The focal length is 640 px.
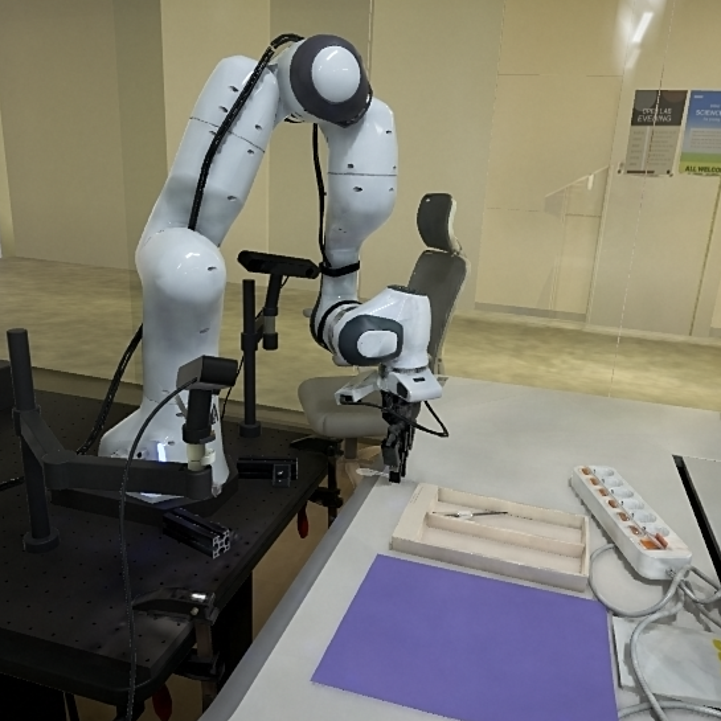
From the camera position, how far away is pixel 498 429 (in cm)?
143.5

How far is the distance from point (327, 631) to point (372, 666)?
79 millimetres

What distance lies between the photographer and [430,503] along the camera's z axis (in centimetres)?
105.1

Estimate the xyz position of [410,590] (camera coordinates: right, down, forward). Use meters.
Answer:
(0.069, 0.313, 0.872)

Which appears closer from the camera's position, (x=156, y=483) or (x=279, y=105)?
(x=156, y=483)

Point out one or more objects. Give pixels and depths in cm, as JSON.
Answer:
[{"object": "white power strip", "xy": [664, 552], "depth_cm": 90.2}, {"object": "power strip cord", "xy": [631, 708], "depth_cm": 68.6}, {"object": "purple sheet", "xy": [433, 621], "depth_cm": 81.5}, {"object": "cream divided box", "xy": [543, 557], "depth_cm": 96.0}]

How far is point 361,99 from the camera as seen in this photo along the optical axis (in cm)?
87.3

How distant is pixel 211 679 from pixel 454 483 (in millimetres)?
560

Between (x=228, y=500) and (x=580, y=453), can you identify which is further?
(x=580, y=453)

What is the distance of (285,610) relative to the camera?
0.83 metres

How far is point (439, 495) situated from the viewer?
110.7 cm

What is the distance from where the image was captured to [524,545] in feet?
3.23

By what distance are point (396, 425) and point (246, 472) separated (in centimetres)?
26.8

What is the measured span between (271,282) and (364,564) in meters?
0.54

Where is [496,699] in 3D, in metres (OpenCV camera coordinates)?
(0.149, 0.370, 0.698)

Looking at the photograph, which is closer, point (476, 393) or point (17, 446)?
point (17, 446)

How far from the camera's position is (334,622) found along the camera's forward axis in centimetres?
80.9

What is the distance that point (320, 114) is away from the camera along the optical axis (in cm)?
86.9
